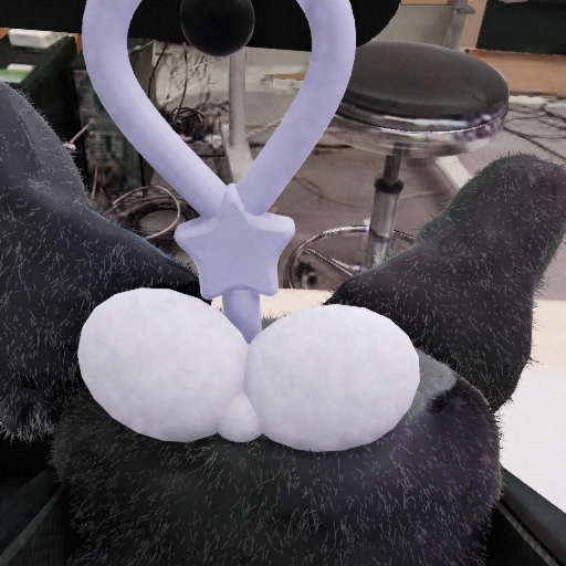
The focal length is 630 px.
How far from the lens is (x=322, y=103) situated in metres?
0.06

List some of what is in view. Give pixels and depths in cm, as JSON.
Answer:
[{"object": "plush toy", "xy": [350, 453], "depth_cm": 6.8}]

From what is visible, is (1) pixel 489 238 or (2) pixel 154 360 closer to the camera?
(2) pixel 154 360

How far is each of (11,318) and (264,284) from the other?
0.03m

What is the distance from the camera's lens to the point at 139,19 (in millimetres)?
107

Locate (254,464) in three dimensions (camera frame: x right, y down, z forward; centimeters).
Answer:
(-0.3, 2.0, 6.9)

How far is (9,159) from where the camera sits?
0.08m

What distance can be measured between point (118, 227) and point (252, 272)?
21mm

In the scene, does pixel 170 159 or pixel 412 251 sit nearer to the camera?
pixel 170 159

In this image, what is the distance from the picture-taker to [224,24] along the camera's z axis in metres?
0.07

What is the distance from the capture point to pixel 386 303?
85mm

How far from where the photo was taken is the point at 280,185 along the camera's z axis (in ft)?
0.22

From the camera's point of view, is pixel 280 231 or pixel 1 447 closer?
pixel 280 231

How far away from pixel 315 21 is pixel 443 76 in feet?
3.17

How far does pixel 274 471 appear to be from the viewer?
68 millimetres

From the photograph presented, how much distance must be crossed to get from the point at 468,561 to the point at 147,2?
97 millimetres

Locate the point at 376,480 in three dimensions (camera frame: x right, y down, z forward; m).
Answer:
(0.010, 0.021, 0.068)

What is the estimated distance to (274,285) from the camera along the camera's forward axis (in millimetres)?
71
